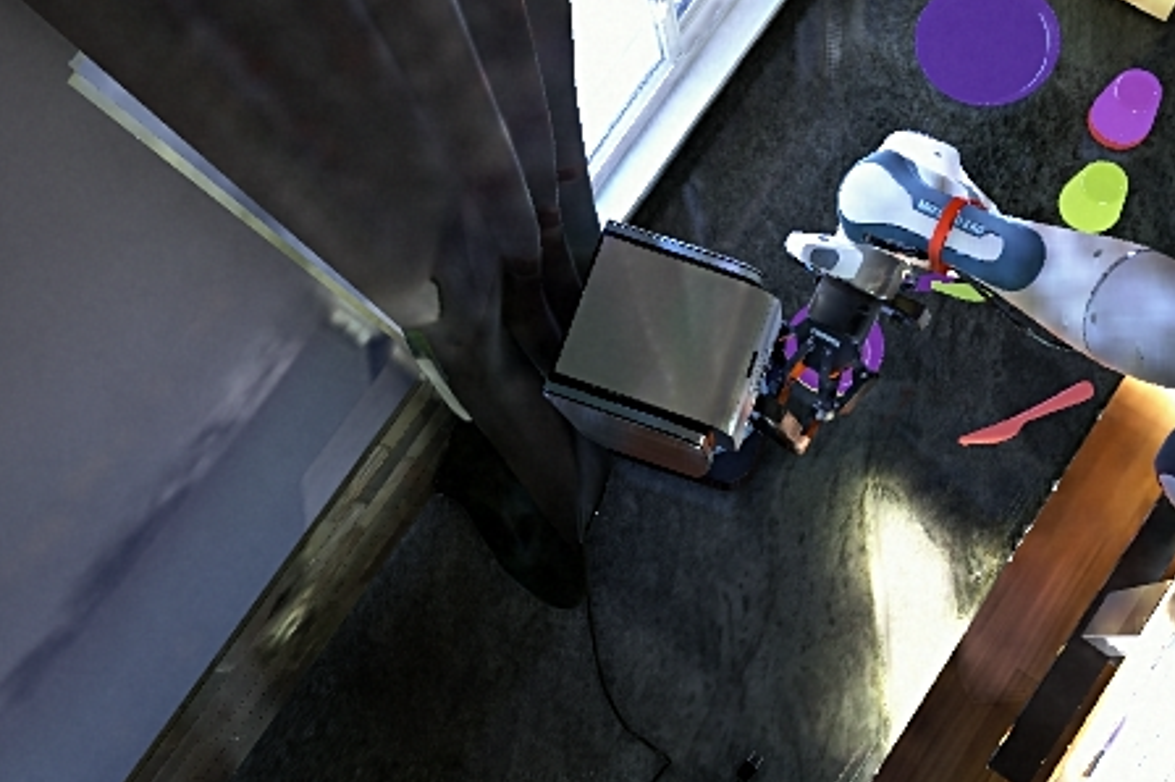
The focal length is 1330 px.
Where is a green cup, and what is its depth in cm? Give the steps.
Location: (1097, 208)
Opposite edges: (1070, 224), (1122, 172)
Span in pixels = √((1122 − 1070)² + (224 − 172)²) = 74 px
Real span ≈ 9.6 cm
Depth = focal length × real span ÷ span in pixels = 1330 × 9.6 ÷ 74 = 172.5 cm
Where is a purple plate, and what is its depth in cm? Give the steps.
Location: (990, 19)
Opposite edges: (916, 40), (1058, 40)
Span in pixels = 1058 − 916 = 142 px
Real span ≈ 18.3 cm
Depth = focal length × real span ÷ span in pixels = 1330 × 18.3 ÷ 142 = 171.4 cm
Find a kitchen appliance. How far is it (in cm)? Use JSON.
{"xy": [675, 381], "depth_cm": 136.4}
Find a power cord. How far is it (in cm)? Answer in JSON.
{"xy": [748, 764], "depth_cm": 158.0}
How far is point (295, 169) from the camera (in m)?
0.899
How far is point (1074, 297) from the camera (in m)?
1.170
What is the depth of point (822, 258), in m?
1.451
